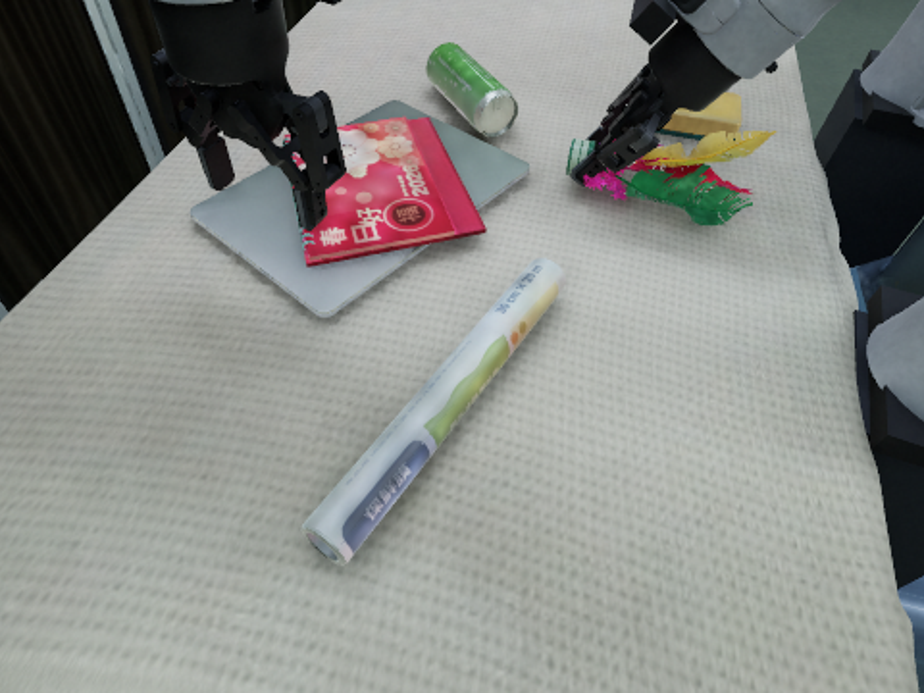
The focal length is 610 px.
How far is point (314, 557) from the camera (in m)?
0.41
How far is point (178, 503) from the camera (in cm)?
43.0
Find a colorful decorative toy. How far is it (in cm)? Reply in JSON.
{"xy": [684, 181], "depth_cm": 61.7}
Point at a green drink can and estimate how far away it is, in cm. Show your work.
Position in the image: (464, 87)
Edge pixels: (454, 106), (488, 72)
Size in the image = sqrt((488 - 454)^2 + (106 - 72)^2) = 48 px
Real size: about 5.4 cm
Depth = focal length * real size / size in the image = 610 * 5.4 / 48 = 68.6 cm
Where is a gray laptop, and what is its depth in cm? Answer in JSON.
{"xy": [249, 214], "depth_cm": 61.0}
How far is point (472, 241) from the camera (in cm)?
60.8
